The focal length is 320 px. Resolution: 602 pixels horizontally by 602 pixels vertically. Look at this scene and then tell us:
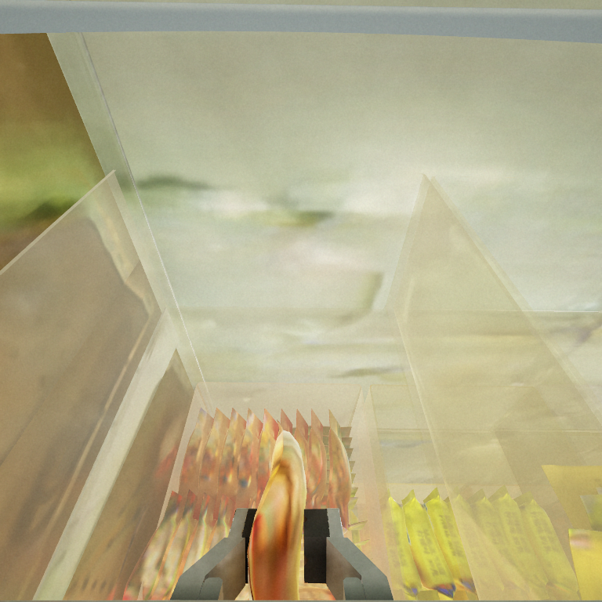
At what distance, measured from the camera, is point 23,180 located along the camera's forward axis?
21.7 centimetres

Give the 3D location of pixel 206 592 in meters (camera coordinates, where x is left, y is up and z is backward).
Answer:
(0.028, -0.085, -0.092)

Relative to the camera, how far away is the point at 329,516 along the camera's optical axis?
0.406 ft

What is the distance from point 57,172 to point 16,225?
58mm

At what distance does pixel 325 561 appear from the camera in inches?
4.51

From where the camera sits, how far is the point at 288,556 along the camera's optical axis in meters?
0.12

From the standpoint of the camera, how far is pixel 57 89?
0.785ft

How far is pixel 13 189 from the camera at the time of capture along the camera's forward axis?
21.0 cm

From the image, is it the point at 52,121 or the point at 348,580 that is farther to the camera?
the point at 52,121

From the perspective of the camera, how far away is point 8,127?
0.20 m

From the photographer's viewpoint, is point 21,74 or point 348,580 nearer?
point 348,580

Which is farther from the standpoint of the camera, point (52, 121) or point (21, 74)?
point (52, 121)

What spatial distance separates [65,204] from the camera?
256mm

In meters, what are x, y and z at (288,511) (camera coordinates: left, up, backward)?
(0.005, -0.082, -0.123)

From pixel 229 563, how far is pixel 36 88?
30.8cm

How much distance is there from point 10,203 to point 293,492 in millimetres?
250

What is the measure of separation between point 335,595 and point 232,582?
36 mm
